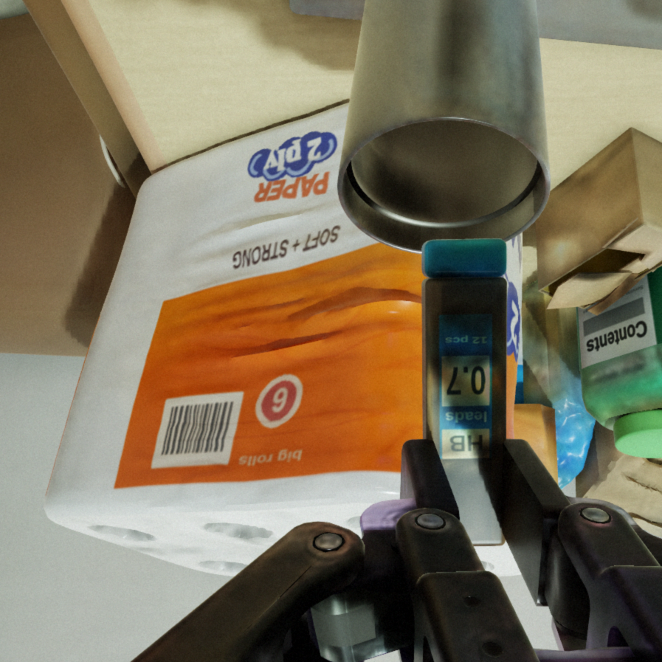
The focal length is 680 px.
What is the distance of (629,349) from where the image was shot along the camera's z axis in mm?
512

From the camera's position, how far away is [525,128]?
9.17 inches

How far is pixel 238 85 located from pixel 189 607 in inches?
19.25

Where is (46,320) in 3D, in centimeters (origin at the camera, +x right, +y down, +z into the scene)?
(-29.5, -1.1, 70.7)

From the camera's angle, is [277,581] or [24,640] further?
[24,640]

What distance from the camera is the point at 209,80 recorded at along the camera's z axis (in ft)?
1.629

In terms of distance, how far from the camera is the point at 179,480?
40.8cm

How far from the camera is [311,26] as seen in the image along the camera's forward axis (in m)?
0.447

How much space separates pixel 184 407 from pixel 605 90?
0.355m

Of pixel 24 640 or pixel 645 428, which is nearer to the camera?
pixel 645 428

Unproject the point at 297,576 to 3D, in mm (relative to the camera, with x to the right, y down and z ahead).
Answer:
(-5, 38, 105)

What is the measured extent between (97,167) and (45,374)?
0.266 m

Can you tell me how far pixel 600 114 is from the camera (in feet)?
1.589

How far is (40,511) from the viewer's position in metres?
0.739

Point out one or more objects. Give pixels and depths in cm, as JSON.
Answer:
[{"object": "pencil lead case", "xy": [451, 401], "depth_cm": 16.0}, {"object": "small carton", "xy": [596, 218], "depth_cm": 49.6}]

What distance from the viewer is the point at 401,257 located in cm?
40.9

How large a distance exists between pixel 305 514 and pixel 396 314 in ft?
0.410

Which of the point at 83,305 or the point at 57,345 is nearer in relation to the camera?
the point at 83,305
